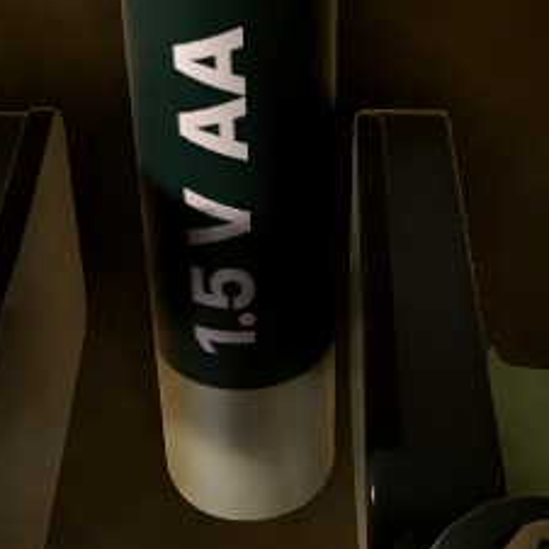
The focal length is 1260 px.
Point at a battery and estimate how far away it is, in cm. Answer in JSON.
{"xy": [227, 392], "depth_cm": 9.4}
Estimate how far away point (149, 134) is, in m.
0.08
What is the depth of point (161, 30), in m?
0.08
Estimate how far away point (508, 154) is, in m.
0.10
